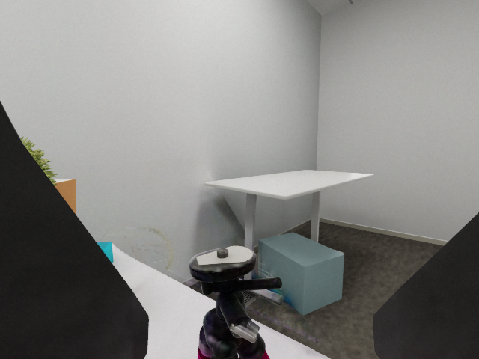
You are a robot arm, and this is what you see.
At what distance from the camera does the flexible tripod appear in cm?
Roughly 11.6 cm

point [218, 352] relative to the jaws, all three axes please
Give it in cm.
1.8 cm left, 3.0 cm down and 4.3 cm forward

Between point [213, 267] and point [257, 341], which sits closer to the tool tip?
Point [213, 267]

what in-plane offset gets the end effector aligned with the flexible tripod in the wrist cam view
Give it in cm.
1.4 cm left and 1.4 cm up

